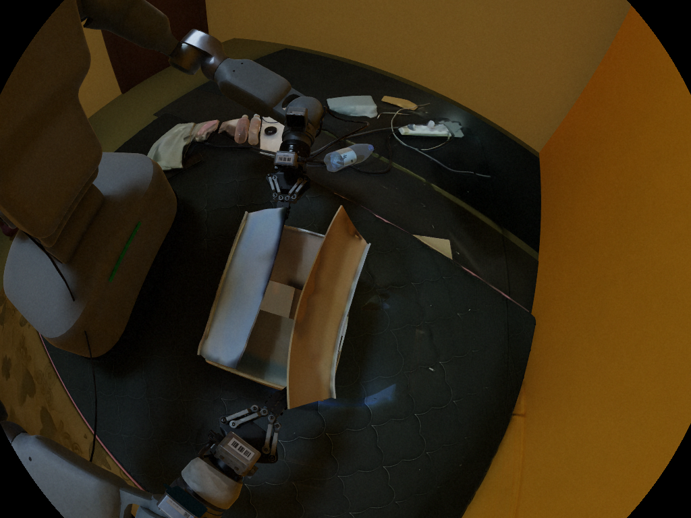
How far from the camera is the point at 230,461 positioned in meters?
0.200

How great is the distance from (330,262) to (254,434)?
11.31 inches

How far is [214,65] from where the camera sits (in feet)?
1.453

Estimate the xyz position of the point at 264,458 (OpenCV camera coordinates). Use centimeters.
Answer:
(-10.2, 25.0, 25.2)

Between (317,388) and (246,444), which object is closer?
(246,444)

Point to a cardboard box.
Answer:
(324, 293)

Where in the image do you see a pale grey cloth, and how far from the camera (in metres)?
(167, 147), 0.796 metres

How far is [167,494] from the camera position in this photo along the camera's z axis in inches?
5.52

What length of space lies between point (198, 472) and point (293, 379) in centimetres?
18.2

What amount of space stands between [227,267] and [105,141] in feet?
4.765

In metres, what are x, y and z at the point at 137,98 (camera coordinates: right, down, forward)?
(-1.476, -1.141, 1.204)

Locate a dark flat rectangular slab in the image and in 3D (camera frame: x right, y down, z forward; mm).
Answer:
(187, 160), at (-619, -388, 858)

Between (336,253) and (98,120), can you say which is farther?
(98,120)

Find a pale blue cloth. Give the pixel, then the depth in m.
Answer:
(348, 102), 1.192 m

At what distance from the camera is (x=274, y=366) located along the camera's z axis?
1.416ft

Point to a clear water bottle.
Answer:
(355,157)

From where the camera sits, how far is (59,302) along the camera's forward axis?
0.319 meters

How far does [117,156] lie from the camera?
52.1cm

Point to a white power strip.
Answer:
(417, 131)

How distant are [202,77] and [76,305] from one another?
5.685 feet

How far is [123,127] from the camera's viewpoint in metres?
1.037

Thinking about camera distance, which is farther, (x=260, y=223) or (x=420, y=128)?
(x=420, y=128)

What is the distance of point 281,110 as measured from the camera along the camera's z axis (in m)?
0.520
